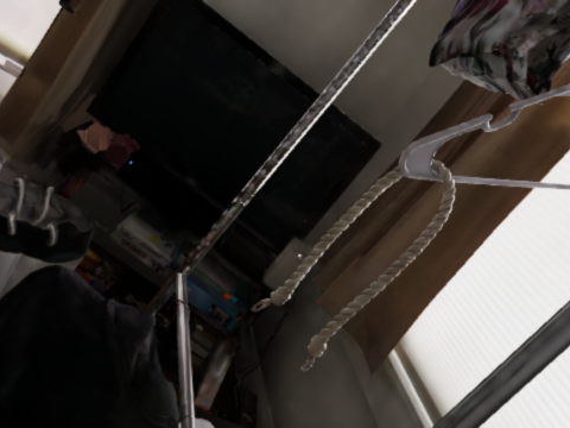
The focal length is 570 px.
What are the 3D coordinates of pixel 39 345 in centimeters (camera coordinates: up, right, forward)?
(-25.3, -47.2, 110.9)

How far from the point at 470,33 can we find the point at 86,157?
1669 millimetres

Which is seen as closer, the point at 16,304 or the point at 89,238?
the point at 16,304

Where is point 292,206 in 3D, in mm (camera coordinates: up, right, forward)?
(31, 31, 2232)

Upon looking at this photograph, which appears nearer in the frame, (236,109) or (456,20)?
(456,20)

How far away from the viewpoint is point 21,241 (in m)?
1.758

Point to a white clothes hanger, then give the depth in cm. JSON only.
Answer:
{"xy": [415, 167], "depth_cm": 56.5}

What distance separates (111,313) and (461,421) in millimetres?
796

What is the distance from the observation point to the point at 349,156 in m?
2.153

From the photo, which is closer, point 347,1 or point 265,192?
point 265,192

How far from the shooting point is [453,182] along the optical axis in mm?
571

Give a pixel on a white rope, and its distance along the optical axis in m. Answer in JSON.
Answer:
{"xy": [436, 224], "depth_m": 0.574}

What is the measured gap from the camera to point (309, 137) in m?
2.152

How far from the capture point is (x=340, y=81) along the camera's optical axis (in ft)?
3.394

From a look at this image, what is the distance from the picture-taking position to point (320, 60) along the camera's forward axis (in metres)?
2.505

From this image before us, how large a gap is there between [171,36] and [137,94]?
258 mm

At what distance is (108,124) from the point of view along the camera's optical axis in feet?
7.282

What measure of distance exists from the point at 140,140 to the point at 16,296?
1.184 meters

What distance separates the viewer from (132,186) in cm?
213.6
